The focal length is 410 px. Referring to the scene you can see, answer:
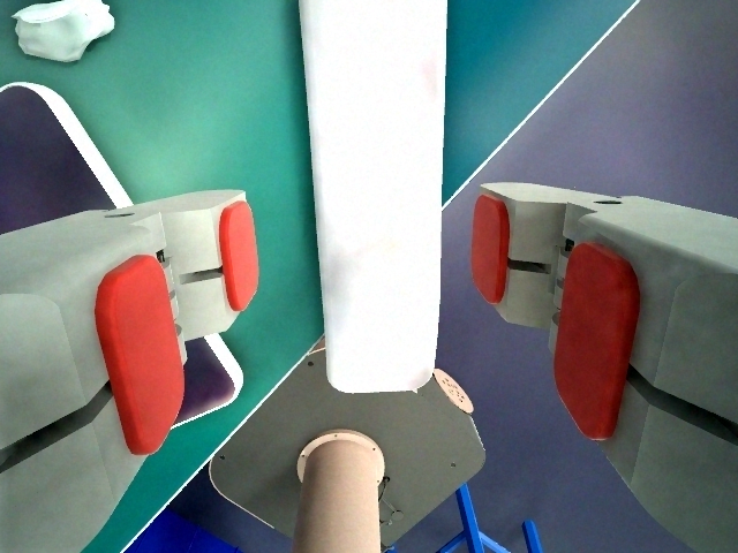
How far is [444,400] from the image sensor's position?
3.079 ft

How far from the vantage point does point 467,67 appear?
172mm

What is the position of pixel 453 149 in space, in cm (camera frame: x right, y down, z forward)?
(3.8, -5.7, 18.2)

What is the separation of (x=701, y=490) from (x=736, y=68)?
1.219 meters

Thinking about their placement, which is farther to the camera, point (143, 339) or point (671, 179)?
point (671, 179)

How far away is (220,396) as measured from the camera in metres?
0.208

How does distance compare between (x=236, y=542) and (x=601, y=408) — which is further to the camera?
(x=236, y=542)

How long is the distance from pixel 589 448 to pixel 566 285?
138.5 centimetres

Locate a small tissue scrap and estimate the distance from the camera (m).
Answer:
(87, 20), 0.157 m

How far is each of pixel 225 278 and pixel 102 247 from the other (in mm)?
50

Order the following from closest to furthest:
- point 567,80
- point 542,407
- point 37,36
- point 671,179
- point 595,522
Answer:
point 37,36 < point 567,80 < point 671,179 < point 542,407 < point 595,522

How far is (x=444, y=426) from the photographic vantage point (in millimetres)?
882

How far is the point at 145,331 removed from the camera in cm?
6.5

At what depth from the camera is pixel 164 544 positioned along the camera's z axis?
1.176 metres

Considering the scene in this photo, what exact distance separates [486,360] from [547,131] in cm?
58.7

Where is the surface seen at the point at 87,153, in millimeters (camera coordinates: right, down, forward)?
(-117, -51, 170)

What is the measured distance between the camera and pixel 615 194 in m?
0.969

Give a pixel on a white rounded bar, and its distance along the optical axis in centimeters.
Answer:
(376,52), 15.9 centimeters

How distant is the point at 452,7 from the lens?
6.48 inches
